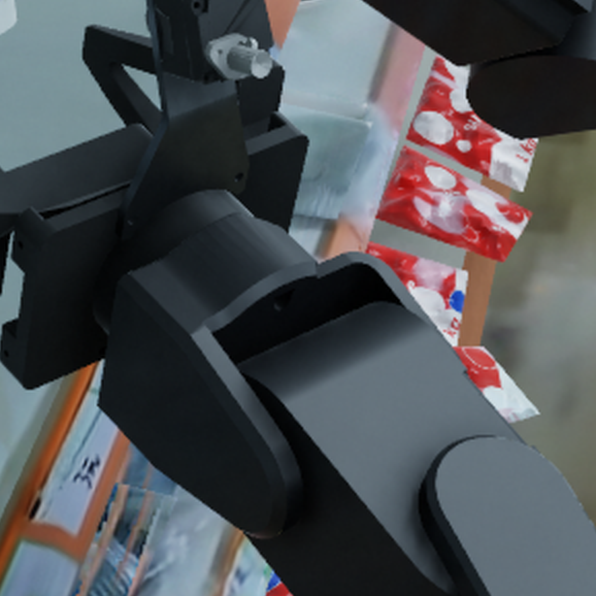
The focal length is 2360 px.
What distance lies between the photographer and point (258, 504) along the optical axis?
654 millimetres

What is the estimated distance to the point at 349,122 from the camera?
178.8 cm

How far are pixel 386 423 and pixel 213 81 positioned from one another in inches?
4.18

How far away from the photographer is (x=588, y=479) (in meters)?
2.488

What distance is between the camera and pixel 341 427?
64.4 centimetres

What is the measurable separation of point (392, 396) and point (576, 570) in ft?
0.240

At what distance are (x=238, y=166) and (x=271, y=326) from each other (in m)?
0.054

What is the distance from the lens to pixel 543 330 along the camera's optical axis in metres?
2.712

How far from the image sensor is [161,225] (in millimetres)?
692

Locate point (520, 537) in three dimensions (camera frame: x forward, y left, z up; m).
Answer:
(0.623, -0.059, -0.063)

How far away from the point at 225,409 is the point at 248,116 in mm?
135

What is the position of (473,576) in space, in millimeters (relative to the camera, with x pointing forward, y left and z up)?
(612, -45, -72)

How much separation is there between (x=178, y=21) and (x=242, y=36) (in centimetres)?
1.8

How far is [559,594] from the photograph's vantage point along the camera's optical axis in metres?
0.614

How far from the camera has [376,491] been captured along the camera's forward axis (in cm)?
63.4

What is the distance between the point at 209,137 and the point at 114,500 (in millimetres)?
730

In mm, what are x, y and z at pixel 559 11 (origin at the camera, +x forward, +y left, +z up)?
(1029, -114, 125)

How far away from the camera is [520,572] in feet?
2.019
